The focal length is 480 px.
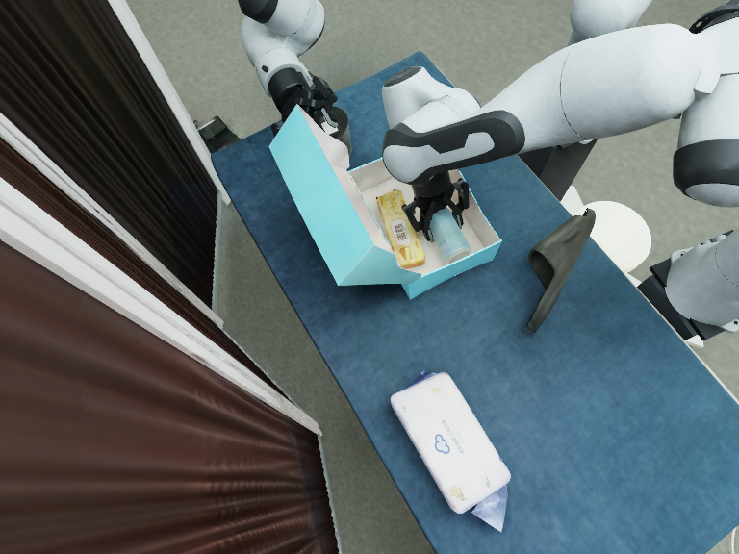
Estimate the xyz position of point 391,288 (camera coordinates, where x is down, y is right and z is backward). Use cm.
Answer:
(2.3, 4.5, -101.1)

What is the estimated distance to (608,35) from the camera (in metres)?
0.51

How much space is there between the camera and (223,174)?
1.14 m

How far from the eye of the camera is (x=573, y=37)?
947mm

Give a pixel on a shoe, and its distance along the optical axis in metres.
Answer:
(567, 250), 0.918 metres

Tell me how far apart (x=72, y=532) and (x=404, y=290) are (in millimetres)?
763

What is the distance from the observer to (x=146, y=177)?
1280mm

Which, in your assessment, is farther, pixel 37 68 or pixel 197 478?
pixel 37 68

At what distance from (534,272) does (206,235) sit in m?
1.16

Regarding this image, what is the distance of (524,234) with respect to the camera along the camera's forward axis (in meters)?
1.04

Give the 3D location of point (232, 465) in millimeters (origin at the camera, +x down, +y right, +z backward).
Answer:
(250, -181, -640)

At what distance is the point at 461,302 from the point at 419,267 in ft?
0.38

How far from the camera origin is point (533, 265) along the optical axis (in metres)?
1.00

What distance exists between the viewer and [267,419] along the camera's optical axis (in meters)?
0.90

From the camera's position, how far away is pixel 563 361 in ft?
3.07

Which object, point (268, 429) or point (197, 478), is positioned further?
point (268, 429)

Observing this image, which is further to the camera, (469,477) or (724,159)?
(469,477)

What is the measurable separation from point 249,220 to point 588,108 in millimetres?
765
